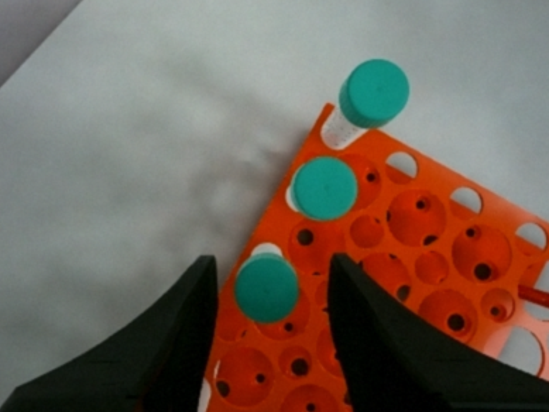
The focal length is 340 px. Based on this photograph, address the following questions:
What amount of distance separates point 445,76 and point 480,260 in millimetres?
123

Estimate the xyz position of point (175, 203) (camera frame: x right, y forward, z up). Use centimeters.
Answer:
(-6.7, 22.3, 0.2)

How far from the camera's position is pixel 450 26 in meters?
0.229

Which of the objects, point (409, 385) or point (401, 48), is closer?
point (409, 385)

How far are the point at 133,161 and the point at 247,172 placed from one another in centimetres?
7.8

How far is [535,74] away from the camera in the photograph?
0.230 meters

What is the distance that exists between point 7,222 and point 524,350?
352mm

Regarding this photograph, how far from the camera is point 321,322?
168mm

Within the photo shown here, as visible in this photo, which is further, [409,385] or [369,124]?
[369,124]

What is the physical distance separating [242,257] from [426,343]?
0.109 m

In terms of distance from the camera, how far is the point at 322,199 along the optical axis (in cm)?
10.6

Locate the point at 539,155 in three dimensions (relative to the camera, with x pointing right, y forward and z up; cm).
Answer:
(17.7, 23.0, 3.4)

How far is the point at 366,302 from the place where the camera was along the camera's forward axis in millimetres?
86

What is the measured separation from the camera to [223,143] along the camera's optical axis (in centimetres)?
22.4

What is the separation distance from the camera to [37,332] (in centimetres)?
22.0

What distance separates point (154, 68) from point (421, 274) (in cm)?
22.3

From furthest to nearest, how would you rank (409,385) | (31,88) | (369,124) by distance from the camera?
(31,88) > (369,124) > (409,385)

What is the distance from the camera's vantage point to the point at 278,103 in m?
0.225

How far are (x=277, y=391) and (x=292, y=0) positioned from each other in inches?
9.44

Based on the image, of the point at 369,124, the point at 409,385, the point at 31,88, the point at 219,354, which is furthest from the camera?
the point at 31,88

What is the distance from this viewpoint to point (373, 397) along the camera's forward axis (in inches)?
3.06

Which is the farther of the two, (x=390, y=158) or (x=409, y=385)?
(x=390, y=158)

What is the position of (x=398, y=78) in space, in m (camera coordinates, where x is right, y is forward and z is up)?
(0.039, 0.106, 0.041)
